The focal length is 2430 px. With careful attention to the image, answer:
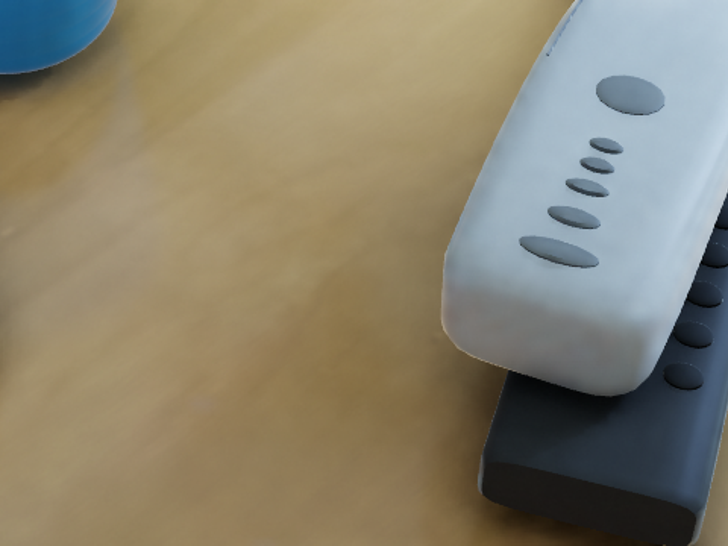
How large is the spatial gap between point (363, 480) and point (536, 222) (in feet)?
0.238

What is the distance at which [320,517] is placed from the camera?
53.8cm

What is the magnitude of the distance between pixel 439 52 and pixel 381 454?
133 millimetres

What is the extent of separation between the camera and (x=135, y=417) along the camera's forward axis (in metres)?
0.554

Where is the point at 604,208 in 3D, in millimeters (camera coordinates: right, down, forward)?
(52, -14, 523)

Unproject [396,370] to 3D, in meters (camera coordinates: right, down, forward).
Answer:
(0.008, 0.023, 0.566)

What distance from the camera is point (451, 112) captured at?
2.045ft

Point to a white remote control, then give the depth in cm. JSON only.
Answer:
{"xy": [596, 243], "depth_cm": 51.7}

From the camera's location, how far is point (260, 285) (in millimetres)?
582

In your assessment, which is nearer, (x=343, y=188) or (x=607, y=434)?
(x=607, y=434)

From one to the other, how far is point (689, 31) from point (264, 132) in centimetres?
11.7

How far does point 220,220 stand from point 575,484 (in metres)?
0.125

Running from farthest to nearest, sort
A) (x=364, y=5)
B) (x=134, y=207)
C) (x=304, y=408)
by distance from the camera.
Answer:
1. (x=364, y=5)
2. (x=134, y=207)
3. (x=304, y=408)

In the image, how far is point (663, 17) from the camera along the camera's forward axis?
0.562 metres

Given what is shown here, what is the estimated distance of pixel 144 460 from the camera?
0.546 metres

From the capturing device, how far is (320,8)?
64.7 centimetres

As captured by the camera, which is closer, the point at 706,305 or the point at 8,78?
the point at 706,305

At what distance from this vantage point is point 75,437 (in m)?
0.549
